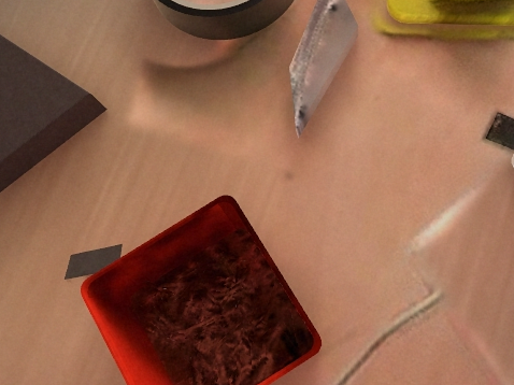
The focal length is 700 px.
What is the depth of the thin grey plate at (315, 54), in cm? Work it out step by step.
Physical size ≈ 2.4 cm
Edges: (297, 47), (340, 65)
Size in pixels = √((340 − 297)² + (65 − 47)²) = 47 px
Depth = focal length × physical size ÷ size in pixels = 700 × 2.4 ÷ 47 = 35.7 cm
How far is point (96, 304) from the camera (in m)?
0.277
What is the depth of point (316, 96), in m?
0.353
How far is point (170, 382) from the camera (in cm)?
30.2
